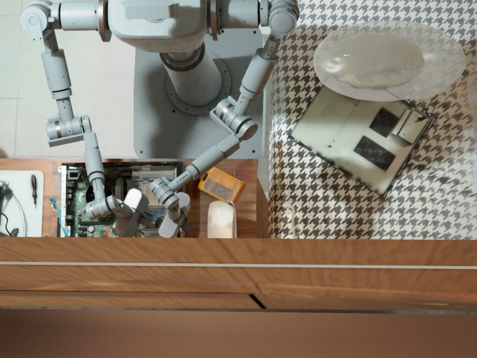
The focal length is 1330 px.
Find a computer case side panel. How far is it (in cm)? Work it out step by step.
Pixel: (344, 128)
Edge pixels: (312, 98), (408, 157)
Size in the image = sqrt((408 - 312)^2 + (157 - 98)^2) = 113 px
True size: about 39.7 cm
Depth = focal length * true size / size in the image = 1330 * 39.7 / 113 = 467.3 cm
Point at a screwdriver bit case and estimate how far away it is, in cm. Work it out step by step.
Pixel: (231, 187)
Edge pixels: (203, 176), (237, 194)
Size in the image = sqrt((237 - 203)^2 + (194 - 176)^2) = 38 px
True size: about 13.9 cm
Depth = focal length * true size / size in the image = 1330 * 13.9 / 38 = 486.5 cm
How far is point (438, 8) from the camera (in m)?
4.73
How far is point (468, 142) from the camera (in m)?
4.64
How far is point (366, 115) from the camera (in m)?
4.69
